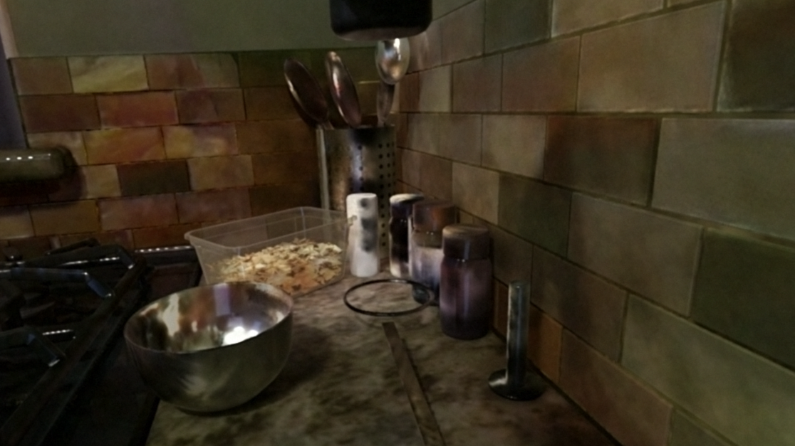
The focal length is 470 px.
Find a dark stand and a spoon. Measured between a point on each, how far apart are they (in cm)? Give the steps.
Dark stand: at (517, 383), depth ≈ 34.3 cm
Spoon: at (309, 97), depth ≈ 60.1 cm
Difference in the image plane ≈ 33.6 cm
Depth difference = 60.1 − 34.3 = 25.8 cm
Straight-line distance = √(difference in the image plane² + depth difference²) = √(33.6² + 25.8²) = 42.4 cm
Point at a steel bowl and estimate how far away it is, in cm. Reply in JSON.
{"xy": [170, 343], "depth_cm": 39.0}
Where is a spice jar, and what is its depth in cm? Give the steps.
Position in the image: (464, 242)
Opposite edges: (465, 223), (465, 339)
Apparent size = 339 − 223 = 116 px
Real size ≈ 10.4 cm
Distance from the camera = focal length × real size ÷ apparent size = 470 × 10.4 ÷ 116 = 42.1 cm
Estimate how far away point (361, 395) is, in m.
0.350
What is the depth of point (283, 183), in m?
0.737
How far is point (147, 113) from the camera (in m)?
0.670
